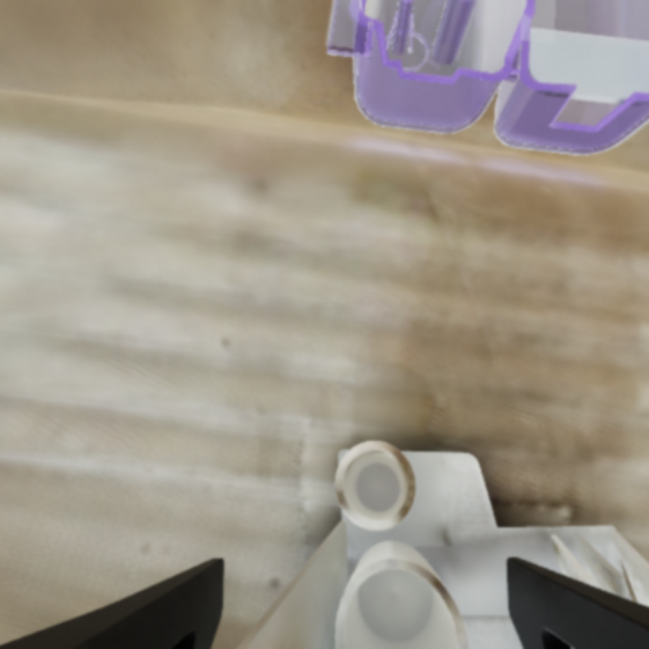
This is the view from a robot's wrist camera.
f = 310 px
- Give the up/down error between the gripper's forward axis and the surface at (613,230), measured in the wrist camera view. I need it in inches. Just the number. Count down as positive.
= -4.2
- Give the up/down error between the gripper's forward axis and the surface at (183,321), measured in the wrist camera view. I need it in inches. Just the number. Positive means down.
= -2.8
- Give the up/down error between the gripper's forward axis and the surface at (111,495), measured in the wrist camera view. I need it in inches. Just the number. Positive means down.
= -0.4
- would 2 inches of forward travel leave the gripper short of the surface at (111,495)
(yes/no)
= no
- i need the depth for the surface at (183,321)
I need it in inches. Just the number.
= 4.5
